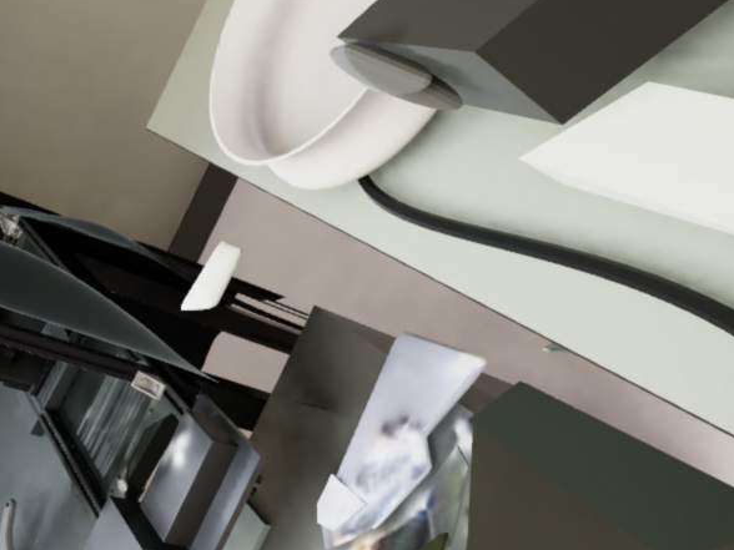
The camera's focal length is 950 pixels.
Seen from the camera, point (130,531) lies at a depth of 0.91 m.
The camera sees point (100,56) at a depth of 2.47 m.
Taking depth into account, point (130,531) and point (383,508) are 0.28 m apart.
The estimated depth of point (23,408) from the camera is 1.39 m.
The depth at point (159,76) is 2.57 m.
Of point (383,508) and point (372,120), nearest the camera position is point (372,120).
From the viewpoint of this photo, point (115,82) is 2.51 m away.
